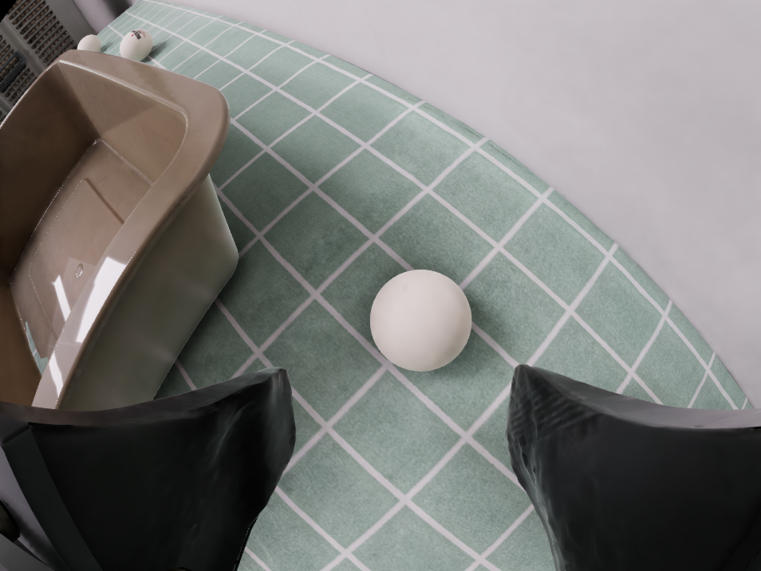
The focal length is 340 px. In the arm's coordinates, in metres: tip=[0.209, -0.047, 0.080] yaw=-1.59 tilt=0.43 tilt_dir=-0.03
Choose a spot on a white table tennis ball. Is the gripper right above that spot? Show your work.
White table tennis ball: at (406, 314)
Going straight down, the gripper lands at: (405, 400)
Error right in the image ~ 0.001 m
Error up in the image ~ 0.029 m
Image right, in the arm's axes = (cos(yaw), sin(yaw)) = (cos(-1.59), sin(-1.59)) = (-0.019, -1.000)
Image up, in the arm's axes = (-sin(yaw), cos(yaw)) = (1.000, -0.019)
Move = error right * image right + error up * image up = 0.001 * (-0.019, -1.000) + 0.029 * (1.000, -0.019) = (0.029, -0.002) m
Target = tip + move = (0.209, -0.047) + (0.029, -0.002) = (0.238, -0.049) m
Length of the move = sqrt(0.029**2 + (-0.002)**2) = 0.029 m
Lined up (within 0.02 m)? 0.029 >= 0.02, so no
